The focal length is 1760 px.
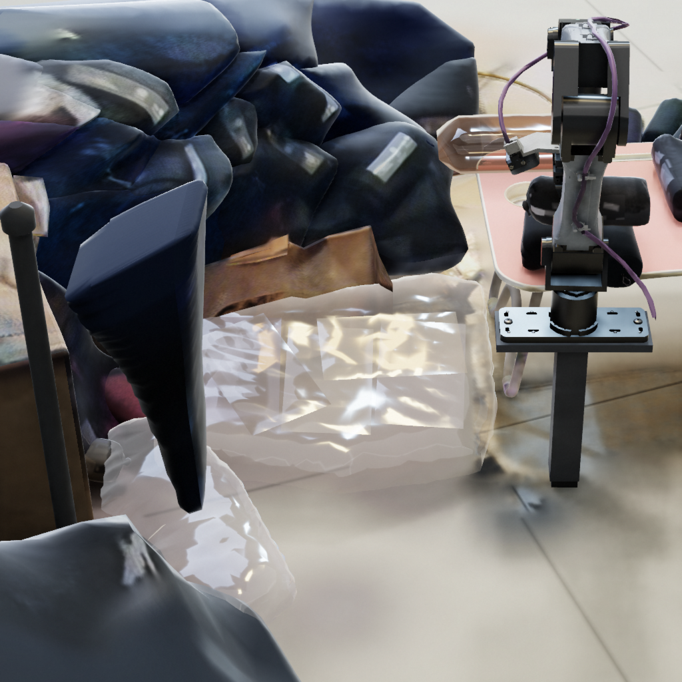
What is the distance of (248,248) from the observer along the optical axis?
270.3cm

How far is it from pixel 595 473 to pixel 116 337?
82.0 cm

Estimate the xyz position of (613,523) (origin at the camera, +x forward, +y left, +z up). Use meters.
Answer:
(2.488, -0.385, -0.258)

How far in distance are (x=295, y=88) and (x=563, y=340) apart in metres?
0.647

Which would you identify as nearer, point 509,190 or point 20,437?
point 20,437

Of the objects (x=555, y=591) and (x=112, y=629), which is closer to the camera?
(x=112, y=629)

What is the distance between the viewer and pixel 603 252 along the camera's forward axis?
2.310 meters

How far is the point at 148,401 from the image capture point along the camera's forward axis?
2205mm

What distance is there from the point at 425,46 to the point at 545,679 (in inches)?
60.94

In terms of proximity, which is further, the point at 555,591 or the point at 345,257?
the point at 345,257

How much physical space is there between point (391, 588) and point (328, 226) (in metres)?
0.630

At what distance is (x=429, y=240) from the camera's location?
2.763 metres

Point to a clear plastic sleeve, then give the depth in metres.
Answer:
[246,371], 2.618 metres

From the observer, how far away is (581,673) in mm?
2262

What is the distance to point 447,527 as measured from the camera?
249.2cm

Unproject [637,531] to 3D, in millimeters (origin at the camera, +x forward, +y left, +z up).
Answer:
(2474, -416, -268)

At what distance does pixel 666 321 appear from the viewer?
2880 millimetres

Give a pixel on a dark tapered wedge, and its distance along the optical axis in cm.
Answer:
(135, 296), 208.0 cm

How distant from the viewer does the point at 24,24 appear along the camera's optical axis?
2812mm
